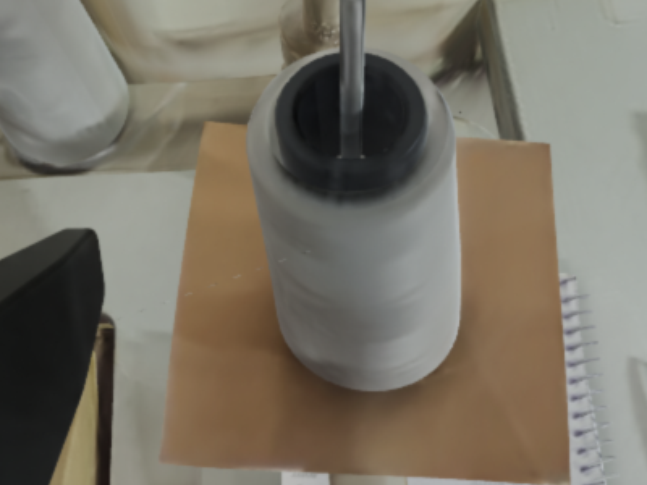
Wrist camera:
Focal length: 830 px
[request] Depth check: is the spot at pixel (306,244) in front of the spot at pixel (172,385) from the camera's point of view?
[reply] Yes.
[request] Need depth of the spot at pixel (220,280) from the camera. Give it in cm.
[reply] 27.0 centimeters.
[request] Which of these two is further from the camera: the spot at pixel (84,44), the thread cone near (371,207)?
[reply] The spot at pixel (84,44).
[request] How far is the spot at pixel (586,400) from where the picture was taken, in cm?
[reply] 39.4 centimeters.
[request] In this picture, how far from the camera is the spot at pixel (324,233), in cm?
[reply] 16.6 centimeters.
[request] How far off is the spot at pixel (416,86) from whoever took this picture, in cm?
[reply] 16.1 centimeters.
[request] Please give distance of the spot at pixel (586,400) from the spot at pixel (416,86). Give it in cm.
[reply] 27.4 centimeters.
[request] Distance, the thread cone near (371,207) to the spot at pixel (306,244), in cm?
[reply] 2.1 centimeters.
